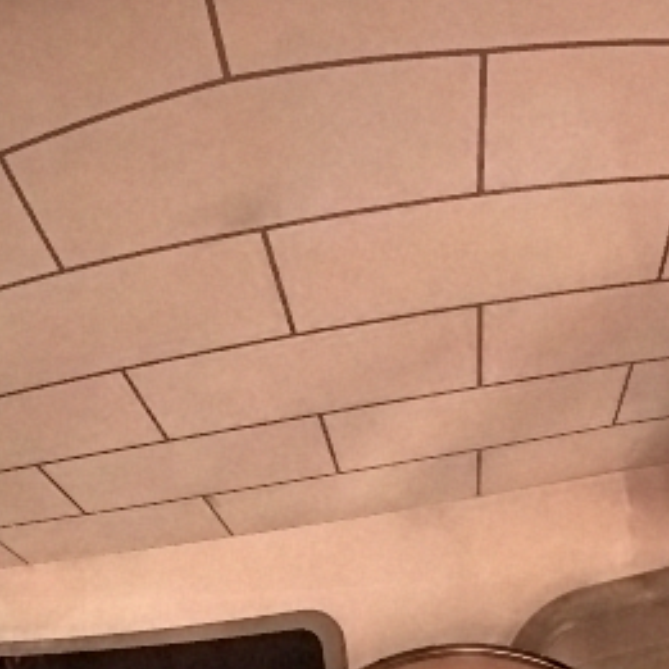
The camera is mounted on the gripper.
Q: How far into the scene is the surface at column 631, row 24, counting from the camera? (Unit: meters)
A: 0.119 m
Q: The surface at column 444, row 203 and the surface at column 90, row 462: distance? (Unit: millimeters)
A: 144 mm
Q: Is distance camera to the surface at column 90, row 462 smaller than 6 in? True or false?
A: false
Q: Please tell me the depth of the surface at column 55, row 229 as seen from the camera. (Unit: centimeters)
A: 14.8 cm
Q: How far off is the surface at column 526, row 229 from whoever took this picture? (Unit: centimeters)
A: 16.0 cm
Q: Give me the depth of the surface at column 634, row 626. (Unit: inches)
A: 9.1 in
